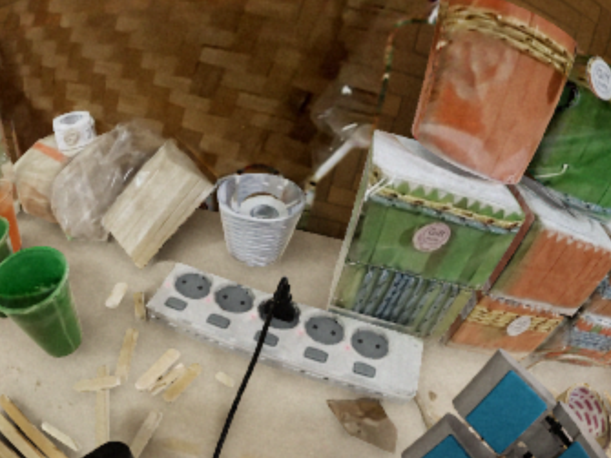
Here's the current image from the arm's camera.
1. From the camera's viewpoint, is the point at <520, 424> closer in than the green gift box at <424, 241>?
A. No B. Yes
B. Yes
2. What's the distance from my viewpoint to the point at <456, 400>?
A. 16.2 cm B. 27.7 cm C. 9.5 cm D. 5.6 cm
C. 9.5 cm
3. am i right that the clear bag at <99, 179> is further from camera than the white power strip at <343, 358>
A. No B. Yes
B. Yes
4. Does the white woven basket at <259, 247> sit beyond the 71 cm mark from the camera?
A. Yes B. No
B. No
